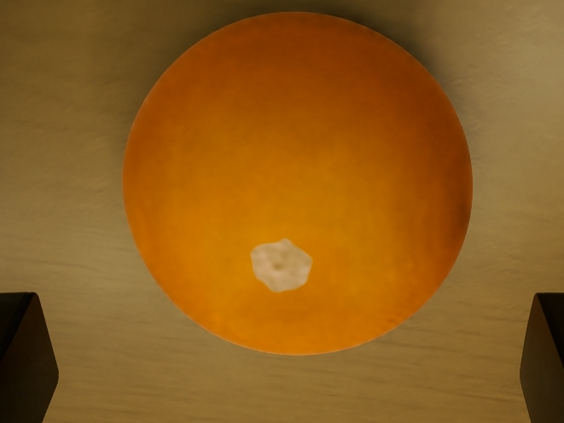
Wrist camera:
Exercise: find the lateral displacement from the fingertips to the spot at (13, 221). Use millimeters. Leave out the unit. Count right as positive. -79
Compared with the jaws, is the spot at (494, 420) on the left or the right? right
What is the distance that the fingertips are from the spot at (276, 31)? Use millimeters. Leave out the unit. 49
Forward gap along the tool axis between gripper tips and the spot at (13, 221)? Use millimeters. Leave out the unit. 58
